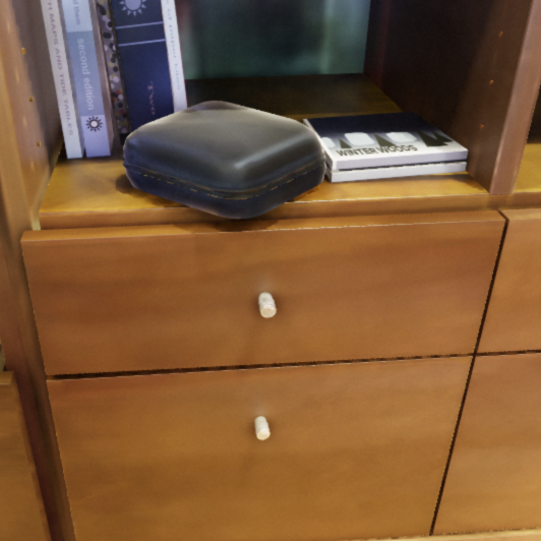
1. From the camera, how far is the black case @ (169, 151)?
That's 462 millimeters.
2. Please tell me whether pixel (342, 221) or the flat book @ (401, 131) is farther from the camera.
The flat book @ (401, 131) is further away.
3. Is pixel (507, 121) nearer the camera than the drawer @ (281, 438) is?
yes
4. Camera distance of pixel (424, 78)?
I'd say 628 millimeters.
5. Q: distance between the flat book @ (401, 131) and the black case @ (169, 151)?
Best guess: 213 millimeters.
